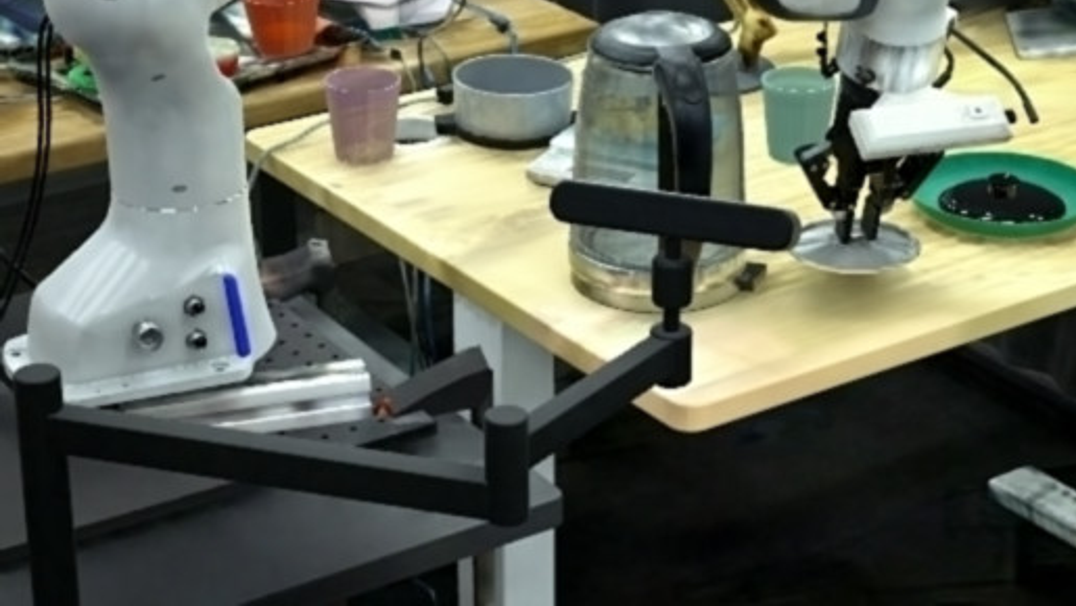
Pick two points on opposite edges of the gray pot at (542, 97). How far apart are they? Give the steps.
True span ≈ 11.9 cm
Edges: (453, 102), (571, 102)
Span in the image = 571 − 453 = 118 px
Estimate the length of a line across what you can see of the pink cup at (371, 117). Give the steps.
True span ≈ 6.4 cm
Edges: (330, 117), (396, 117)
Span in the image = 396 − 330 = 66 px
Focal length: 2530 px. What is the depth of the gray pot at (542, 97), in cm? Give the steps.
Distance = focal length × true span / span in the image = 2530 × 11.9 / 118 = 255.1 cm
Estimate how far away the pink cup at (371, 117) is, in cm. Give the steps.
Distance = focal length × true span / span in the image = 2530 × 6.4 / 66 = 245.3 cm
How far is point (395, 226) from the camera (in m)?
2.35
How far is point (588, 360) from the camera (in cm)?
211.9
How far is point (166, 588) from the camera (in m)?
1.90
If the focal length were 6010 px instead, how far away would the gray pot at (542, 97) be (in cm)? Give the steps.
Distance = focal length × true span / span in the image = 6010 × 11.9 / 118 = 606.1 cm
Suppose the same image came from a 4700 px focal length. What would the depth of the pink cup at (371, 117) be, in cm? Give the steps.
Distance = focal length × true span / span in the image = 4700 × 6.4 / 66 = 455.8 cm
